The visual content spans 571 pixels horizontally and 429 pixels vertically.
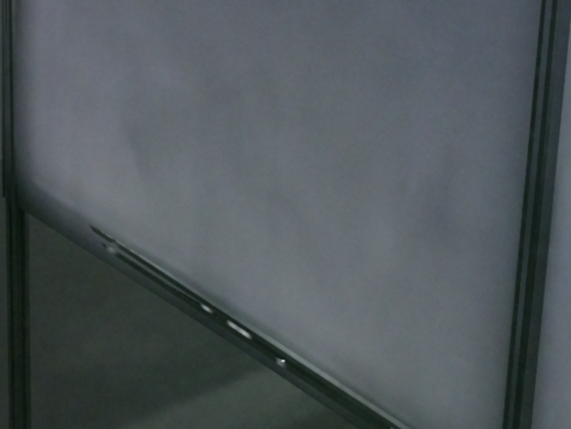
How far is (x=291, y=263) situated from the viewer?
4.154m

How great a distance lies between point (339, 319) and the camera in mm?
4098

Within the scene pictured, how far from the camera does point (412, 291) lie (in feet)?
12.922

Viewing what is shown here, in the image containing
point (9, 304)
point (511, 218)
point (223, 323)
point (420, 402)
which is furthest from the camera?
point (9, 304)

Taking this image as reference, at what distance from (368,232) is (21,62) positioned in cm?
86.4

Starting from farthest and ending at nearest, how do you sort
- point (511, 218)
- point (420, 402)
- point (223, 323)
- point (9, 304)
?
point (9, 304), point (223, 323), point (420, 402), point (511, 218)

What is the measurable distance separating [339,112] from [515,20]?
426mm

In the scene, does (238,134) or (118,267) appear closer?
(238,134)

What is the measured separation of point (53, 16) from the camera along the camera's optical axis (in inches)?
175.86

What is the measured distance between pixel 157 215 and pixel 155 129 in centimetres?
15.0

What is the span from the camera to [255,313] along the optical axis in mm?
4268

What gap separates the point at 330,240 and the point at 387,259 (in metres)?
0.127

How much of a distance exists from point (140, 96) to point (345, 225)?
0.494 m

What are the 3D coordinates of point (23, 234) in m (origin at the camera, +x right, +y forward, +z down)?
(-0.450, 4.752, 0.034)

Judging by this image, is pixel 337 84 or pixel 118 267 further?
pixel 118 267

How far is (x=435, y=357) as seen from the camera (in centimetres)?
393.9

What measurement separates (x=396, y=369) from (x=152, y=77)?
63.9 cm

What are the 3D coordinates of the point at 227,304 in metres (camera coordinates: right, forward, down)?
(-0.091, 4.320, 0.140)

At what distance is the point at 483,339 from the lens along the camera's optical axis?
3842 mm

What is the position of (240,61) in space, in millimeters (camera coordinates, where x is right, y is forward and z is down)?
(-68, 4108, -228)

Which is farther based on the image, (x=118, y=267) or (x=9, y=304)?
(x=9, y=304)

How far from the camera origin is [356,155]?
3952mm

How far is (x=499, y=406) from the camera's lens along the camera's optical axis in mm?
3857
